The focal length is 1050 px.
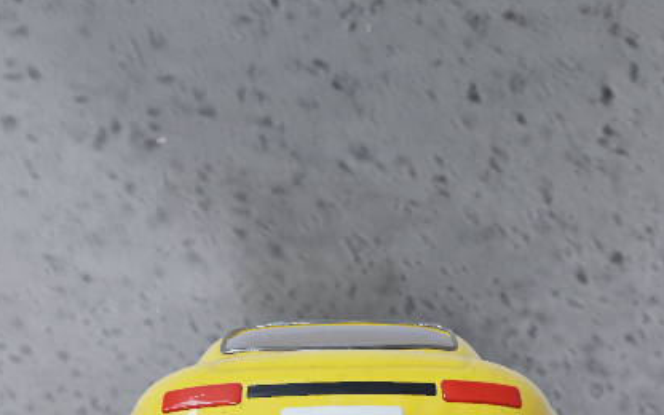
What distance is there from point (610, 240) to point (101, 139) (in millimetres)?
90

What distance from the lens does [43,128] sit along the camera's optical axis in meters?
0.181

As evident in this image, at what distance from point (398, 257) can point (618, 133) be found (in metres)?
0.044

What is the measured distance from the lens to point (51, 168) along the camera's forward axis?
182 millimetres

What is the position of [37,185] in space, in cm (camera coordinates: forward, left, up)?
(18.2, 5.1, 0.4)

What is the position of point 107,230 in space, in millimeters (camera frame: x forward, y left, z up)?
(182, 39, -4)

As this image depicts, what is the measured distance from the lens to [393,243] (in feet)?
0.602

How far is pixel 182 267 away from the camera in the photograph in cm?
18.2

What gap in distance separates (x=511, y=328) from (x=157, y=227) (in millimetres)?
64

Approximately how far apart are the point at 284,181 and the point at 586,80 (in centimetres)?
5.6

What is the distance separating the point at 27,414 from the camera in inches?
7.17

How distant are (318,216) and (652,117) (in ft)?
0.200

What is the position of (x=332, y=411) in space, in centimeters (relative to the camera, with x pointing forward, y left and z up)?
(9.4, 0.0, -1.8)

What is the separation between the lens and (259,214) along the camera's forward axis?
0.599 feet

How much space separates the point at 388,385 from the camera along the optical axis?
9.6cm

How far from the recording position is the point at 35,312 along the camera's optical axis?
0.597 feet

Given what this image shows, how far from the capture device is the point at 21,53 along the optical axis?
0.181 m

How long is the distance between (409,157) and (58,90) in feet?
0.203
